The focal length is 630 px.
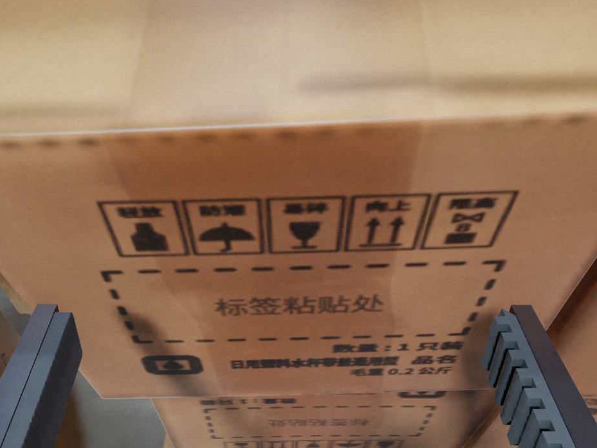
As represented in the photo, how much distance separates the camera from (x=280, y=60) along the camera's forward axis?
0.106 meters

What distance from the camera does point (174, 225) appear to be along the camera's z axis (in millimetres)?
118

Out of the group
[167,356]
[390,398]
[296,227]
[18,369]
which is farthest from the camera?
[390,398]

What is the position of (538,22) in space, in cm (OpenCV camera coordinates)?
(4.1, -3.4, 10.9)

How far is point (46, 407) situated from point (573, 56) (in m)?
0.102

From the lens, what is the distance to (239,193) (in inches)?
4.37

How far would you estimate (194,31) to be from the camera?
111 mm

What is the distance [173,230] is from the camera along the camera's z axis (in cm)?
12.0

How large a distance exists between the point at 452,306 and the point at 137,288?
7.3cm

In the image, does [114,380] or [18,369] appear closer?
[18,369]

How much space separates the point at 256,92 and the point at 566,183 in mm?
57

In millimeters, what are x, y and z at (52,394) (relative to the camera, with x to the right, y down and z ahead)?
(-40, 28, 100)

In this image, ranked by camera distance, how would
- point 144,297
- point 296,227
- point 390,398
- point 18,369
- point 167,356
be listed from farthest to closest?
point 390,398
point 167,356
point 144,297
point 296,227
point 18,369

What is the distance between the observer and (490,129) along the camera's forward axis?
0.328ft

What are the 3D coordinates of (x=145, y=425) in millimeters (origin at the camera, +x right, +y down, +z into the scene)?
(-135, 178, 547)

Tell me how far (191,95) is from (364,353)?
9.5cm

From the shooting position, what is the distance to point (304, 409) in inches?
9.30

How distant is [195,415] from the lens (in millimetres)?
238

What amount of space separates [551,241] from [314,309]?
5.4 cm

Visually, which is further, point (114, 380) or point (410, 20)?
point (114, 380)

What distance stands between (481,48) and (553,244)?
0.045 meters

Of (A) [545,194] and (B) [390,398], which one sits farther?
(B) [390,398]

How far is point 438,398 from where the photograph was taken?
229mm
